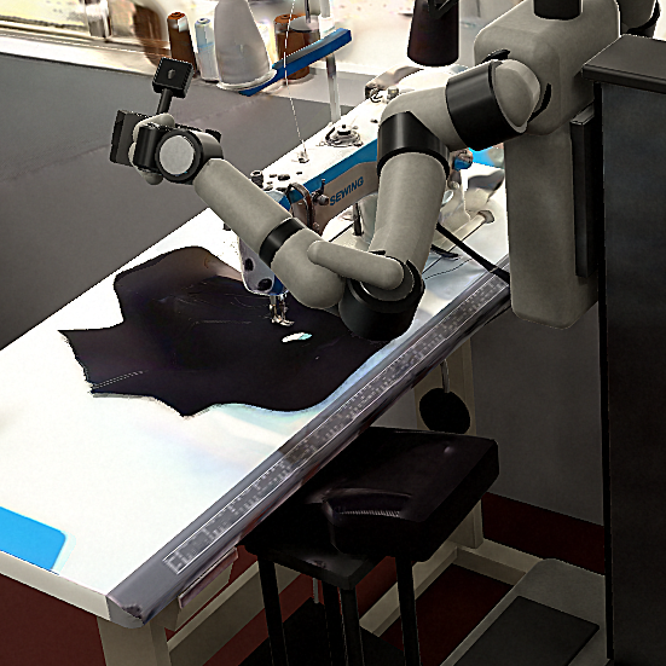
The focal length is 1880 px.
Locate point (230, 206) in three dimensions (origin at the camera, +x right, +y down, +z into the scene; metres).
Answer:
(-0.118, -0.146, 2.157)

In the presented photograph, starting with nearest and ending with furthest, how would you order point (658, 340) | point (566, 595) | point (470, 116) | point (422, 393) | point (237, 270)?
point (470, 116) → point (658, 340) → point (237, 270) → point (566, 595) → point (422, 393)

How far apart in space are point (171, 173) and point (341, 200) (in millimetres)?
472

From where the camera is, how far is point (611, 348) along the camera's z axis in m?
2.452

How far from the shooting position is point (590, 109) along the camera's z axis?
2.327 m

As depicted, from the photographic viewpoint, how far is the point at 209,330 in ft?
8.729

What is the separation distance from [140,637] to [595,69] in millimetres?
1022

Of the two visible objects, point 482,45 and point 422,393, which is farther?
point 422,393

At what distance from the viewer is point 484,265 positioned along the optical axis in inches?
106.99

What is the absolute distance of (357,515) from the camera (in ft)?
7.814

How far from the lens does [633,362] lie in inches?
96.04

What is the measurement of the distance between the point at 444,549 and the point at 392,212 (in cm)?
132.2

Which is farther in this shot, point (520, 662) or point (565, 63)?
point (520, 662)

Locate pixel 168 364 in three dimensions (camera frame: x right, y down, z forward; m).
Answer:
(-0.226, 0.043, 2.590)

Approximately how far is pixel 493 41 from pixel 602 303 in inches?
15.22

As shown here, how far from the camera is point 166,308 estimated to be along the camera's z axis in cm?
272.3

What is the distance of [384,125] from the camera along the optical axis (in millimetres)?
2263

